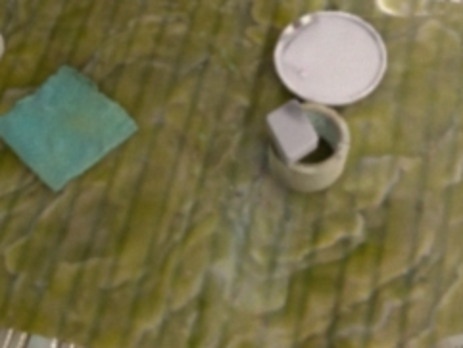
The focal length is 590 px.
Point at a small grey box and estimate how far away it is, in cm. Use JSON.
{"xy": [291, 149], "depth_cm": 70.2}
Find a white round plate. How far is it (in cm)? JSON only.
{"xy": [329, 54], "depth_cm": 82.9}
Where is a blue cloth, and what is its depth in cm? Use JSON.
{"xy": [77, 137], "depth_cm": 80.7}
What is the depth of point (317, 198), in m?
0.763
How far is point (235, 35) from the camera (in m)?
0.864
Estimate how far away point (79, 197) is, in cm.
78.2
